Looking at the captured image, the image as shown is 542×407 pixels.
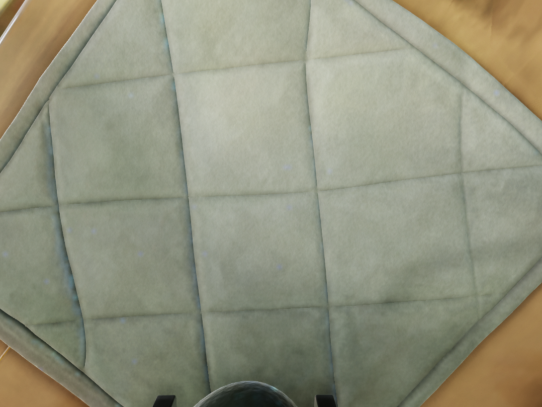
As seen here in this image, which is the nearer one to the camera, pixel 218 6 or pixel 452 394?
pixel 218 6

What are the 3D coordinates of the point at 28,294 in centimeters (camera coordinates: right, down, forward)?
(-10.4, 3.9, 14.3)

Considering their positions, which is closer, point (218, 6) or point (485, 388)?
point (218, 6)

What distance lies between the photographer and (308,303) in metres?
0.145

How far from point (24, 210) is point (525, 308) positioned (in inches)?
8.65

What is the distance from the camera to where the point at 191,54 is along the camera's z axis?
5.32 inches

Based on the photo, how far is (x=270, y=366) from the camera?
0.147 metres

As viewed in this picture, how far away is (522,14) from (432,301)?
120 millimetres

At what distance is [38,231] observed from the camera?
14.1cm

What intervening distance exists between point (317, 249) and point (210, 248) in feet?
0.147

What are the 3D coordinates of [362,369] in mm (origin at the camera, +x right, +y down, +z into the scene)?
(40, 72, 147)

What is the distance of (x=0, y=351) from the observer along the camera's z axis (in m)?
0.155

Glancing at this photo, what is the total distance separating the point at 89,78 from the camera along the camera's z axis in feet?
0.448

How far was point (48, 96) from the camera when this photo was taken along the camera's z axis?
0.454 ft

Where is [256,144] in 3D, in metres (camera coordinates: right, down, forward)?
(-0.006, -0.024, 0.138)

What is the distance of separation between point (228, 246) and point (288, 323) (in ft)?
0.138

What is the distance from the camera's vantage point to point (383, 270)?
0.466 ft

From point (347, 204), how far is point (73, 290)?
12.3 cm

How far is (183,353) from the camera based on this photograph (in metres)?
0.146

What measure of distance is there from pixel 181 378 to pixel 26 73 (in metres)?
0.146
